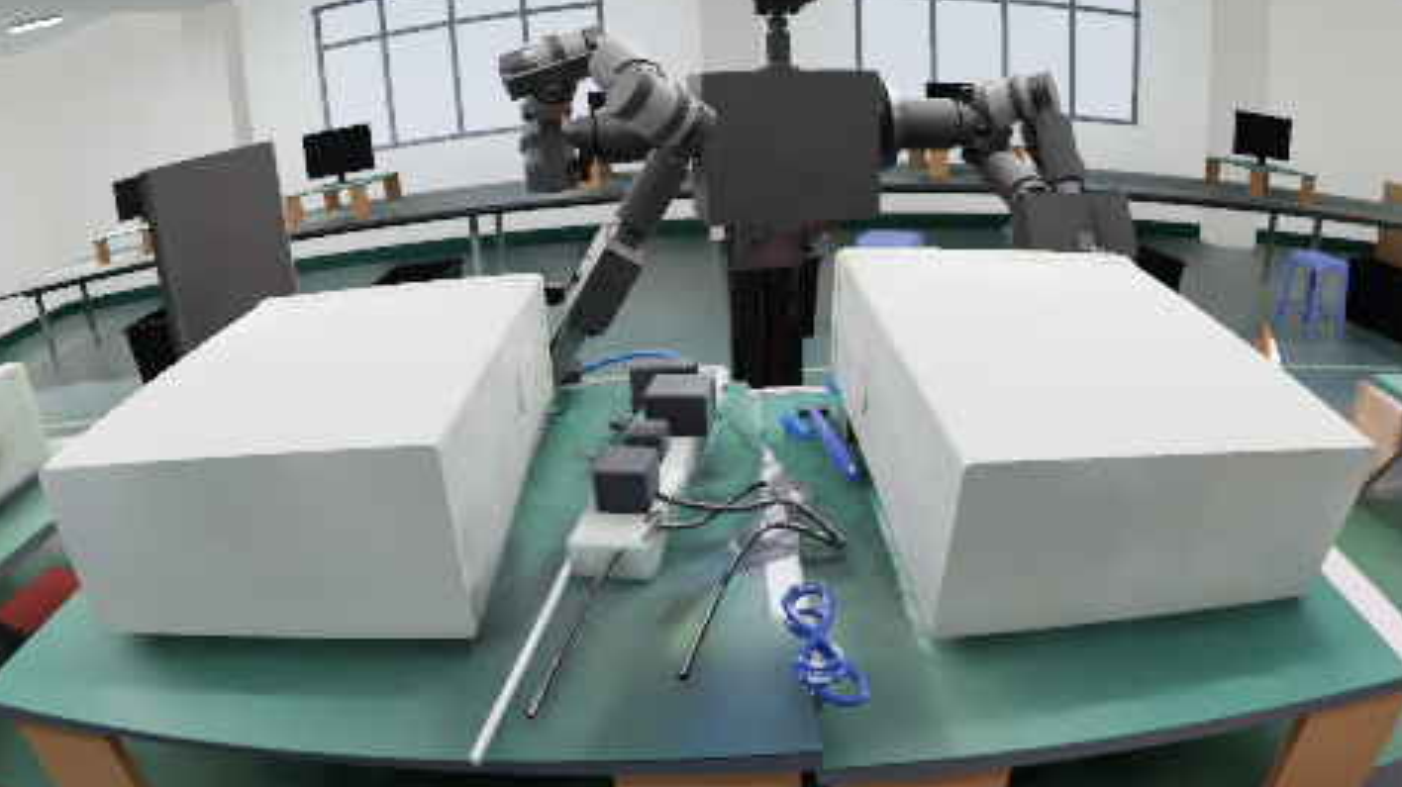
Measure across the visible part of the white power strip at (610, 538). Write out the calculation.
True size ~ 7.3 cm
Edges: (570, 535), (668, 543)
Size in the image = sqrt((668 - 570)**2 + (543 - 535)**2) = 98 px
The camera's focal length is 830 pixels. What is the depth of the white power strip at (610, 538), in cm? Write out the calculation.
Depth = focal length * true size / size in the image = 830 * 7.3 / 98 = 61.8 cm
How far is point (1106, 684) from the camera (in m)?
0.475
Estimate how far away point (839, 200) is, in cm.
128.0
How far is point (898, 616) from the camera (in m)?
0.556
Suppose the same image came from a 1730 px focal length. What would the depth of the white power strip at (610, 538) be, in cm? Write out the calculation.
Depth = focal length * true size / size in the image = 1730 * 7.3 / 98 = 128.9 cm
